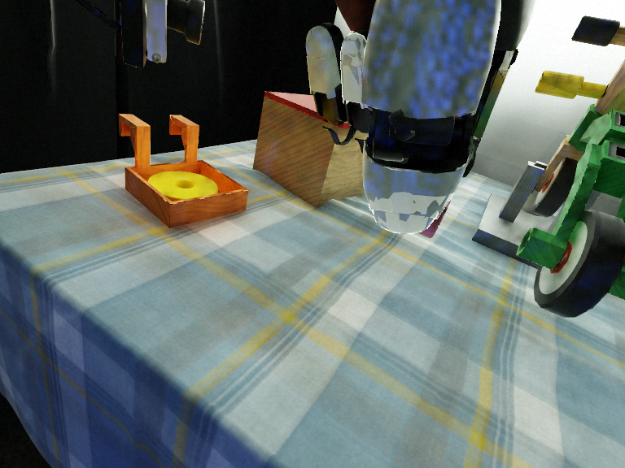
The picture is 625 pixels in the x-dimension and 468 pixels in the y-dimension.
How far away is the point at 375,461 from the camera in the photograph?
112mm

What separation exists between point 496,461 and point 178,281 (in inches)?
5.85

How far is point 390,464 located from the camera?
4.42 inches

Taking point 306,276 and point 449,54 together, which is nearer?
point 449,54

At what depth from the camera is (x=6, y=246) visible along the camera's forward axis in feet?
0.512

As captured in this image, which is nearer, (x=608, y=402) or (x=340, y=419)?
(x=340, y=419)

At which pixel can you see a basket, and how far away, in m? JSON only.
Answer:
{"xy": [167, 209], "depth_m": 0.194}

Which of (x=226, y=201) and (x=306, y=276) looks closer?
(x=306, y=276)

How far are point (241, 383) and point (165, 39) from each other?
133mm

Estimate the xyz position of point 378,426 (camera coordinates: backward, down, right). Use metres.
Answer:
(-0.123, 0.070, 0.024)

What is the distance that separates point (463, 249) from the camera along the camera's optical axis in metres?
0.270

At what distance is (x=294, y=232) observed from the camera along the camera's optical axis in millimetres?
229

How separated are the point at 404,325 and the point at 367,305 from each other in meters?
0.021

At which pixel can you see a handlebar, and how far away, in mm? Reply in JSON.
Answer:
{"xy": [587, 35], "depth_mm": 226}

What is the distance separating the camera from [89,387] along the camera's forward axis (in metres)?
0.156

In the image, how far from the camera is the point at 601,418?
15.2 cm

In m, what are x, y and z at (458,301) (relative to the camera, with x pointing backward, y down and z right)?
(-0.204, 0.041, 0.088)

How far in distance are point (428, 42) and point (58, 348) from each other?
19.6 centimetres

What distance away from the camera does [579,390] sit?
16.4cm

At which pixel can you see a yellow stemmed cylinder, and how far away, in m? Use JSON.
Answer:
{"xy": [551, 86], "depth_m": 0.253}
